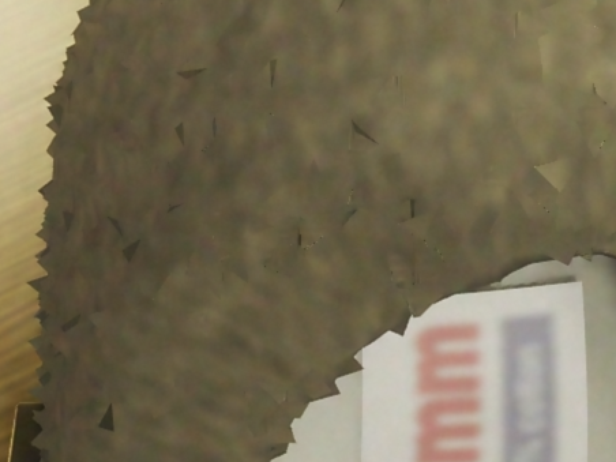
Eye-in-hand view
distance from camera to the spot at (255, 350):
9.4 centimetres
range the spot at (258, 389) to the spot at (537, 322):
5.1 centimetres
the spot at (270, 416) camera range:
9.6 centimetres
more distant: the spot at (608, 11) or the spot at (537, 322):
the spot at (537, 322)
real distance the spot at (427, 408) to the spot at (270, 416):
4.9 centimetres
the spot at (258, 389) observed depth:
9.5 centimetres
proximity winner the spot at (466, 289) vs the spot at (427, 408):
the spot at (466, 289)
